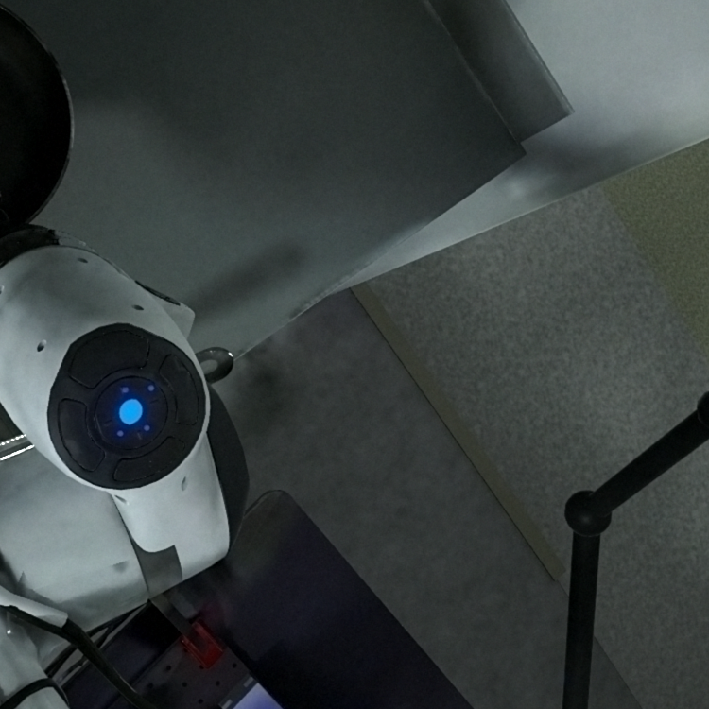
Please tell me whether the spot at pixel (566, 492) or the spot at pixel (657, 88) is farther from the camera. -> the spot at pixel (566, 492)
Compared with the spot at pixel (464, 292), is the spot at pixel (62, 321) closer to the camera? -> yes
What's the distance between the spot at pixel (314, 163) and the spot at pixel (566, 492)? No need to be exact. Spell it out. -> one hundred thirty-two centimetres
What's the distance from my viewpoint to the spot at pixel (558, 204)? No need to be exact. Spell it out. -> two hundred seventeen centimetres
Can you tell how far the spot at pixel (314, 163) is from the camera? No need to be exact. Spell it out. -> ninety-nine centimetres
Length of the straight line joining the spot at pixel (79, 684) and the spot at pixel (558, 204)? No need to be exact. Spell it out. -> one hundred fifty-two centimetres
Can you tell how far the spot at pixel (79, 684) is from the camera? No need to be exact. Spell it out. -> one hundred three centimetres
